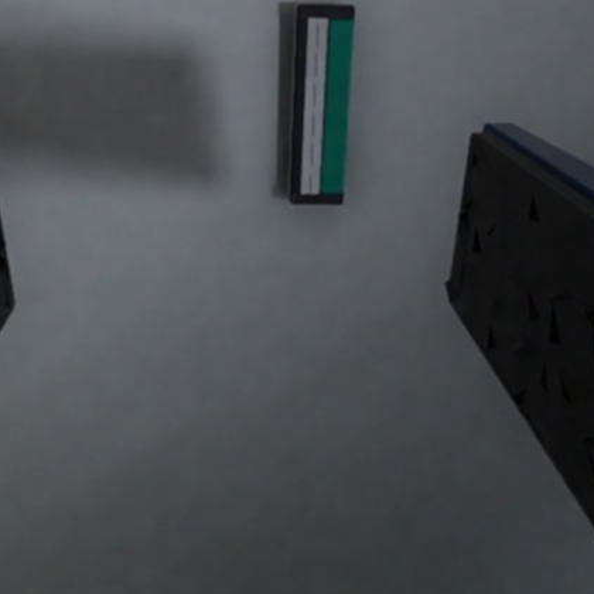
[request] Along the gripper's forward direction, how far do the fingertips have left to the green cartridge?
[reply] approx. 4.0cm
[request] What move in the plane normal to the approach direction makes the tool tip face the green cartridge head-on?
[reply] right: 1.8cm, up: 0.7cm
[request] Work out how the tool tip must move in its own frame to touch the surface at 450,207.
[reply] right: 4.6cm, down: 1.4cm, forward: 4.2cm
